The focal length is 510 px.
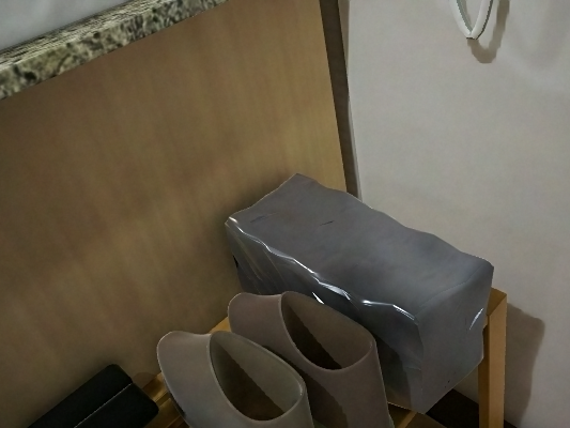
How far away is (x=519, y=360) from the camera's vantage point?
766mm

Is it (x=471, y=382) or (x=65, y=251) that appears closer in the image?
(x=65, y=251)

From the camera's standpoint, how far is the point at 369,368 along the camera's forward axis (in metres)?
0.429

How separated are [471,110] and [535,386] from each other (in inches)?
17.49

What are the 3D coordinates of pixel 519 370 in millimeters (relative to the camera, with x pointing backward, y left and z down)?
(-779, -353, 236)

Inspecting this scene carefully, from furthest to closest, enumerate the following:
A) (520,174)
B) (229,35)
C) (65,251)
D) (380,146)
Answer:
(380,146) > (520,174) > (229,35) > (65,251)

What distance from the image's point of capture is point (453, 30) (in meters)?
0.561

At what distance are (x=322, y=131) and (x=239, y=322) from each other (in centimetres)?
29.9

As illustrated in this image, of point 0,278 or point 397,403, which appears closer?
point 0,278

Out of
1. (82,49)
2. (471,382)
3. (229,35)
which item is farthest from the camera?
(471,382)

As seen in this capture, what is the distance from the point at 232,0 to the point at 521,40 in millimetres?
299

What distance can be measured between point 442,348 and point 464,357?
0.178ft

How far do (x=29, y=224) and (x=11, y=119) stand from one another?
0.321 ft

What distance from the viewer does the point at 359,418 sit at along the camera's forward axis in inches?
18.18

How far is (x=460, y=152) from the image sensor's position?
642 millimetres

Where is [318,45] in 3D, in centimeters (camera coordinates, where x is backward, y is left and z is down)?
(-65.8, -4.3, -21.7)

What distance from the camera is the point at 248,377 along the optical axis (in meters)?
0.502

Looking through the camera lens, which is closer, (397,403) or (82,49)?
(82,49)

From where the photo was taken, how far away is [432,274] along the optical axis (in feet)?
1.548

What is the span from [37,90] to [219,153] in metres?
0.217

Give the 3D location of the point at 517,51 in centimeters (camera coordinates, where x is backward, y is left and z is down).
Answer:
(-52.4, -23.5, -16.4)

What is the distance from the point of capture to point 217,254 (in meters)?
0.647

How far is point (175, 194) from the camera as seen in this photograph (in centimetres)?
57.2
